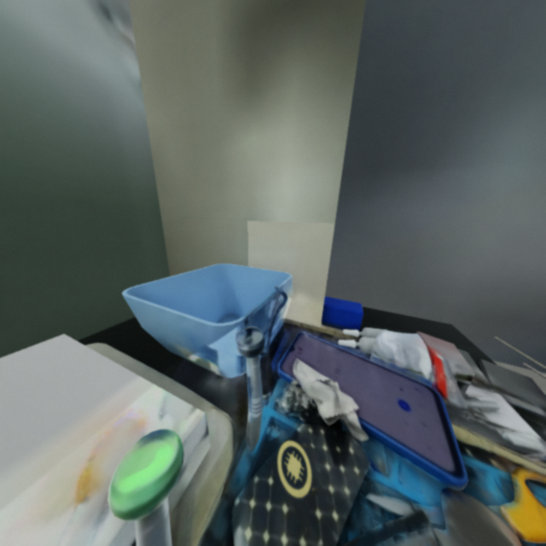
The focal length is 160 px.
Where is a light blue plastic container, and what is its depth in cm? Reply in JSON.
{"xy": [212, 304], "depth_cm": 29.1}
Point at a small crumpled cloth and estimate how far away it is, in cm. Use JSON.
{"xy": [335, 407], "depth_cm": 14.6}
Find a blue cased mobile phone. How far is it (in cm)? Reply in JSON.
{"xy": [381, 412], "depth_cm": 14.9}
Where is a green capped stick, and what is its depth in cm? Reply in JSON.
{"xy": [149, 461], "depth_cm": 4.6}
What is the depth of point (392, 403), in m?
0.156
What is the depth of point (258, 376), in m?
0.094
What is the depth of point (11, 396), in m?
0.088
